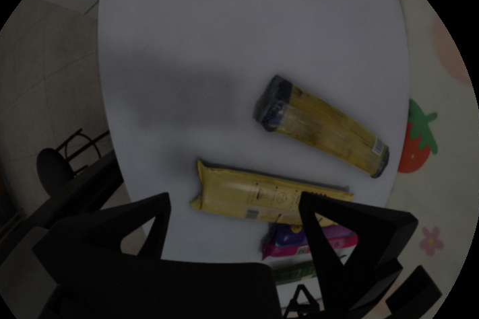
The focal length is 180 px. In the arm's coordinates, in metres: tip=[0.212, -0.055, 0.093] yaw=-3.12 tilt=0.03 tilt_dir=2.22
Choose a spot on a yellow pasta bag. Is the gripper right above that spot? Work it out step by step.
Yellow pasta bag: at (278, 208)
Where the gripper would land: (227, 137)
Error right in the image ≈ 0.084 m
Error up in the image ≈ -0.110 m
Image right, in the arm's axes = (cos(yaw), sin(yaw)) = (cos(-3.12), sin(-3.12)) = (-1.000, -0.022)
Image up, in the arm's axes = (-sin(yaw), cos(yaw)) = (0.022, -1.000)
Move = error right * image right + error up * image up = 0.084 * (-1.000, -0.022) + (-0.110) * (0.022, -1.000) = (-0.086, 0.108) m
Target = tip + move = (0.212, -0.055) + (-0.086, 0.108) = (0.126, 0.053) m
Length of the move = sqrt((-0.086)^2 + 0.108^2) = 0.138 m
Lined up (within 0.02 m)? 0.138 >= 0.02, so no
